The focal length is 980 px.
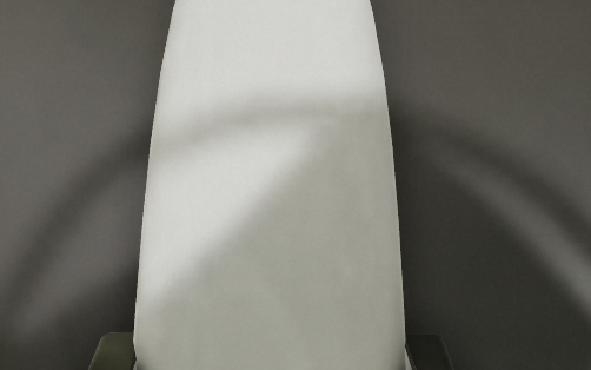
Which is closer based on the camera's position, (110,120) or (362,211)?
(362,211)

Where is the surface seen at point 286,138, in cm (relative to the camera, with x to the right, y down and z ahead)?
(-0.1, -0.7, 15.7)

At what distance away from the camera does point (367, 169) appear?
0.156m

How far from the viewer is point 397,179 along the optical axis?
197 mm

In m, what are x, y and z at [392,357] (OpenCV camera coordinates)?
(0.014, 0.025, 0.144)

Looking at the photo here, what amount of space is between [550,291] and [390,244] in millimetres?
49

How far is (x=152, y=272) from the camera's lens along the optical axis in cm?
14.9

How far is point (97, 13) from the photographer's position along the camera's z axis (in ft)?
0.695

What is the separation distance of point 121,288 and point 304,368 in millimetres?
57

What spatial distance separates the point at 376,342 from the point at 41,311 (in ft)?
0.233

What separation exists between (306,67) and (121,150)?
52mm

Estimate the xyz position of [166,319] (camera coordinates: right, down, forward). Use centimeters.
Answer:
(-1.9, 2.0, 14.4)

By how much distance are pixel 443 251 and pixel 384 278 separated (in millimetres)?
44

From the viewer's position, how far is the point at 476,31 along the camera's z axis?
0.213 m

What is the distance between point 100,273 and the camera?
0.611 ft

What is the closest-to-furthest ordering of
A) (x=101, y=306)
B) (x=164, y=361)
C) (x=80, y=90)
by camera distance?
(x=164, y=361), (x=101, y=306), (x=80, y=90)

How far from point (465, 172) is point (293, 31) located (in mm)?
52

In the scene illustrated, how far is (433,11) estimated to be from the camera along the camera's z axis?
0.215 meters

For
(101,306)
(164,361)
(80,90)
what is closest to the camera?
(164,361)

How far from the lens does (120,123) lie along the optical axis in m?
0.200

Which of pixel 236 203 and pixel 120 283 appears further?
pixel 120 283

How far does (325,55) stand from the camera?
16.5 centimetres
